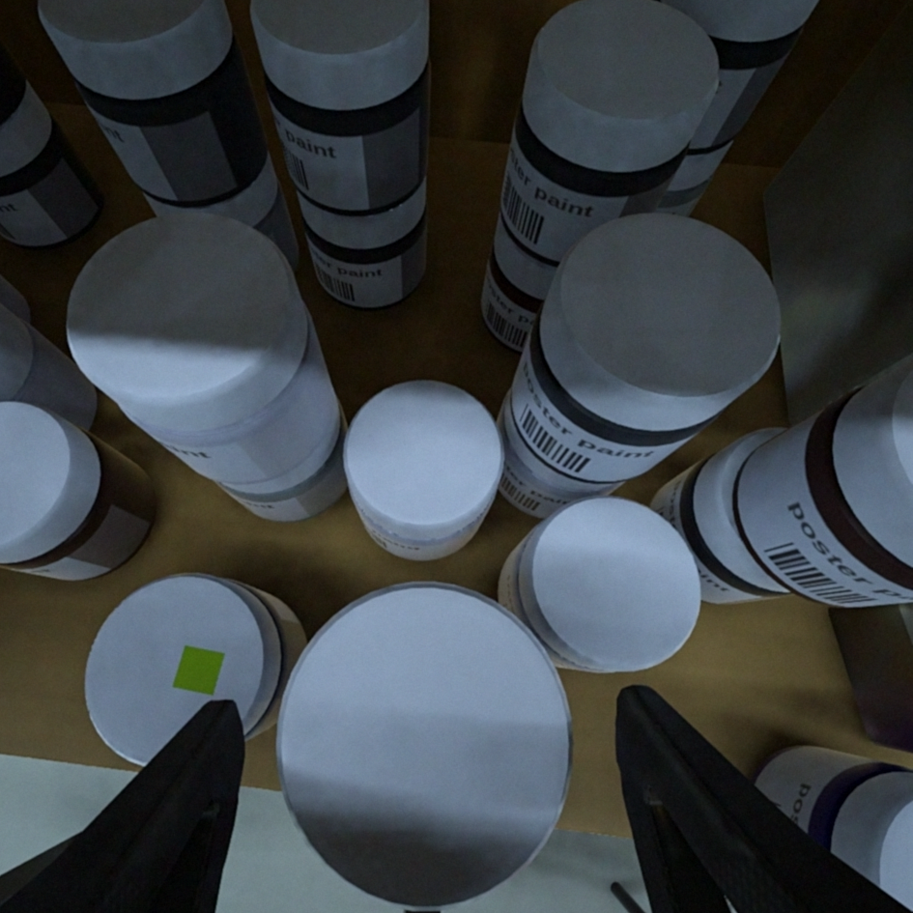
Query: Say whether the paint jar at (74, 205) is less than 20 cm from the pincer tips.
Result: No.
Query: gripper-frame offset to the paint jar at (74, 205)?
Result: Left 14.5 cm, up 7.5 cm, forward 19.2 cm.
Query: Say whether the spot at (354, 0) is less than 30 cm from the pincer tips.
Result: Yes.
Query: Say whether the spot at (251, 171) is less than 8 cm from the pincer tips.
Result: No.
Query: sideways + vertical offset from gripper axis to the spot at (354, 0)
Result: Left 1.6 cm, up 12.5 cm.
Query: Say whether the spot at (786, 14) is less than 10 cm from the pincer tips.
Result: No.
